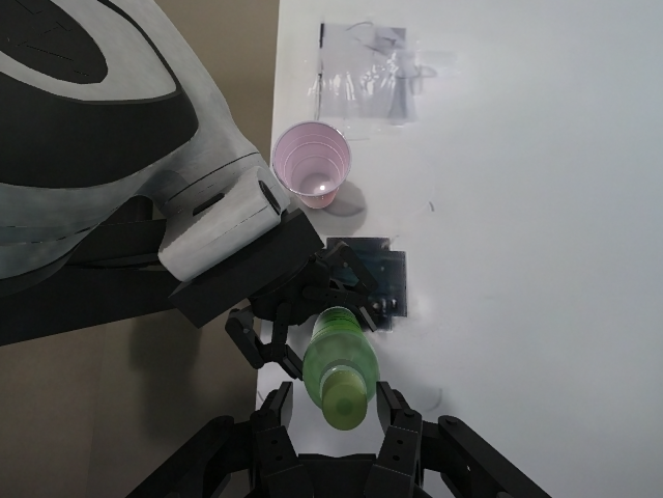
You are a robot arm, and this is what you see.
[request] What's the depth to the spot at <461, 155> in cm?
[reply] 39.3 centimeters
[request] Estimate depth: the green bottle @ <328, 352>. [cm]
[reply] 18.3 centimeters
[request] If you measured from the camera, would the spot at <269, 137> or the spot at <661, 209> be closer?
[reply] the spot at <661, 209>
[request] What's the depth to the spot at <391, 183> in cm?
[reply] 38.8 centimeters
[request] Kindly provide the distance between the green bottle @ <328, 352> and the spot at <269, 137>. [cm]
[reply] 124.1 centimeters
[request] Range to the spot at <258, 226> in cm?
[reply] 12.5 centimeters
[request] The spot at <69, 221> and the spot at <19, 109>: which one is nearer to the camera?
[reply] the spot at <19, 109>
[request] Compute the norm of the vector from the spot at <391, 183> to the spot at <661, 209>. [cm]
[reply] 43.8 centimeters
